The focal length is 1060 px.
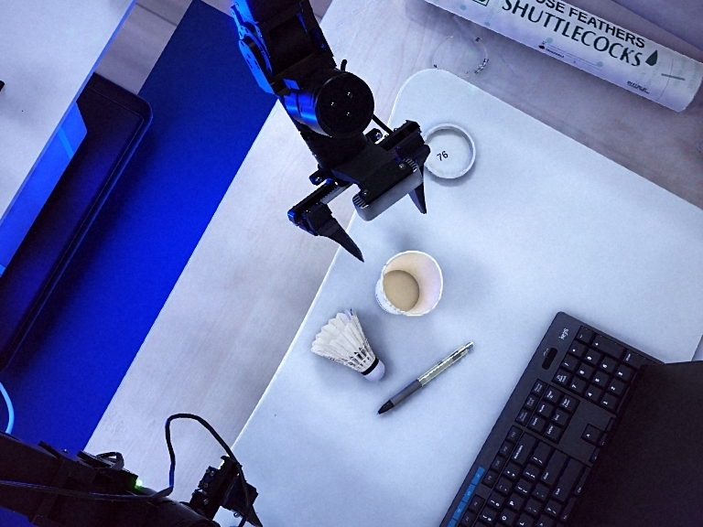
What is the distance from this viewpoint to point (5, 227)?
1.676 meters

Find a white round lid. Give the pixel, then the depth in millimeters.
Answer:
(444,137), 1272 millimeters

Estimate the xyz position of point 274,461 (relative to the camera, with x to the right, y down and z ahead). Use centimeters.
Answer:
(-8.7, 22.2, 119.1)

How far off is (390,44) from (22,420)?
1.039 metres

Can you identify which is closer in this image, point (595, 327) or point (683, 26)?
point (595, 327)

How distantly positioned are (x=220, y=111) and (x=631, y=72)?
3.145 feet

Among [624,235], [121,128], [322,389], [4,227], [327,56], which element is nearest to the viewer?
[327,56]

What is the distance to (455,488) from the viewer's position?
3.988ft

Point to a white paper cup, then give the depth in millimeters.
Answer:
(420,294), 1231 millimeters

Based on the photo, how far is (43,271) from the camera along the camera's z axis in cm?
183.9

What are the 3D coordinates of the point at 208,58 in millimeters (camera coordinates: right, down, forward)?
(-280, -402, 2075)

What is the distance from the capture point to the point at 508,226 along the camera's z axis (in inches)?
49.96

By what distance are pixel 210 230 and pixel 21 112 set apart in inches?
10.32

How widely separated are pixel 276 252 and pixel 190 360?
0.543ft

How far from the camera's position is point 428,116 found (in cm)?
127.4

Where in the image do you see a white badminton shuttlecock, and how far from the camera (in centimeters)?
[344,329], 116.5 centimeters

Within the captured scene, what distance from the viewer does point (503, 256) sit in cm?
126.3

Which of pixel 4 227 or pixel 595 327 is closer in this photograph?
pixel 595 327

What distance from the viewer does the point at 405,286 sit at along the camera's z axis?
123.4 cm

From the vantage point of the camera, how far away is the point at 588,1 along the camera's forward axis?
1387mm
